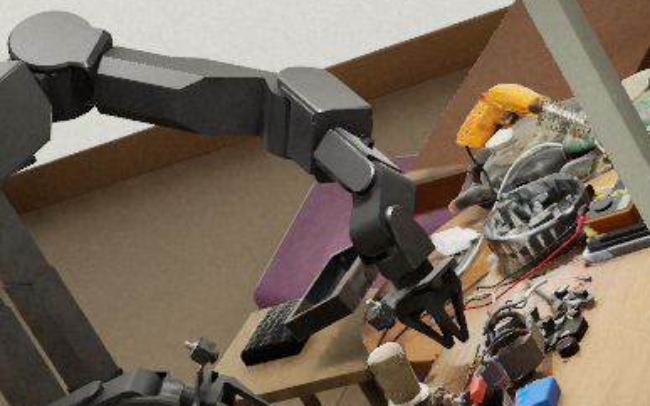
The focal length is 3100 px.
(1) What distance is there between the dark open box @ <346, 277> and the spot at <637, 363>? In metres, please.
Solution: 0.97 m or so.
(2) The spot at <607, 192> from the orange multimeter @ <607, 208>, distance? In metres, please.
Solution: Looks like 0.18 m.
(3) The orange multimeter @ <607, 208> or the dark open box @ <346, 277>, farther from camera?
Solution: The dark open box, I'd say.
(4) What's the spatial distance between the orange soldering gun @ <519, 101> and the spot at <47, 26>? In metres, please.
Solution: I get 0.66 m.
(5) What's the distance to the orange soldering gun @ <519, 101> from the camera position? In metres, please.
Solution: Estimated at 4.28 m.
